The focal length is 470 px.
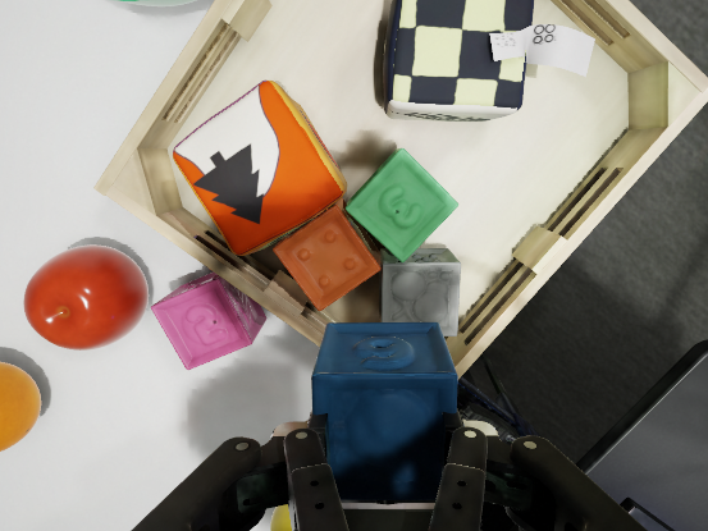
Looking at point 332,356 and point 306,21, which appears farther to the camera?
point 306,21

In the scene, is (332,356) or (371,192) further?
(371,192)

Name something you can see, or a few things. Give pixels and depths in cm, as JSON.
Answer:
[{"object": "red fruit", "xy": [90, 283], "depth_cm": 32.7}, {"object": "magenta block", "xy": [210, 310], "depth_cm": 33.9}, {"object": "green block", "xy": [401, 225], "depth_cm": 31.8}, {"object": "blue block", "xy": [362, 397], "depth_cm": 17.8}]

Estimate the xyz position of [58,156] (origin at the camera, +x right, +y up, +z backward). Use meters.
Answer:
(-0.223, 0.082, -0.370)

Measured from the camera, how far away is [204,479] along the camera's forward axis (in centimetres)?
14.0

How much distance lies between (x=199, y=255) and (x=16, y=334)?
200 millimetres

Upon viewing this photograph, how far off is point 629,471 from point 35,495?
20.59 inches

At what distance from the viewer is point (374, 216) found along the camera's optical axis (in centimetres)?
31.9

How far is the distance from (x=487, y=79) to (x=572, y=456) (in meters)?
1.26

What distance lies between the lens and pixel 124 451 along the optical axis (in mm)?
428

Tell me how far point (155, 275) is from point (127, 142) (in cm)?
11.7

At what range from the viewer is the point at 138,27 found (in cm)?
34.7

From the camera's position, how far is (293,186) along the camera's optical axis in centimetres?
28.0

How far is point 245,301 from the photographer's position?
370mm

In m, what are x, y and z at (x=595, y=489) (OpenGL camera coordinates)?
(0.069, -0.063, -0.130)

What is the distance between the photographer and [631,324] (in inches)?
45.29

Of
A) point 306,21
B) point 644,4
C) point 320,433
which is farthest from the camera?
point 644,4

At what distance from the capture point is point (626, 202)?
108.5 cm
